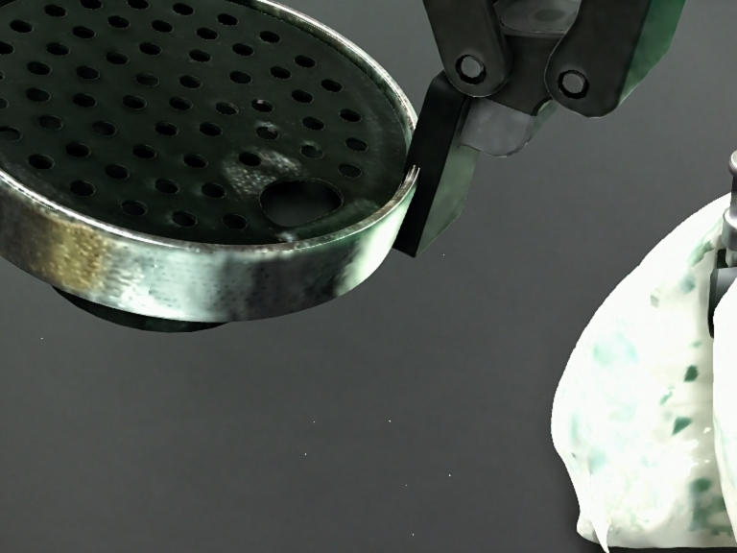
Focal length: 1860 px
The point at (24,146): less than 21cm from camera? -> nope
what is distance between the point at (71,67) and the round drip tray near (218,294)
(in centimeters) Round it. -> Looks like 6cm.
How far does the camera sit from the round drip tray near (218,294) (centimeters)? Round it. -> I'd estimate 31cm.
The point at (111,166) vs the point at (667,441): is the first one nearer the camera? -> yep
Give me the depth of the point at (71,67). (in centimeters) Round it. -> 34cm or so.
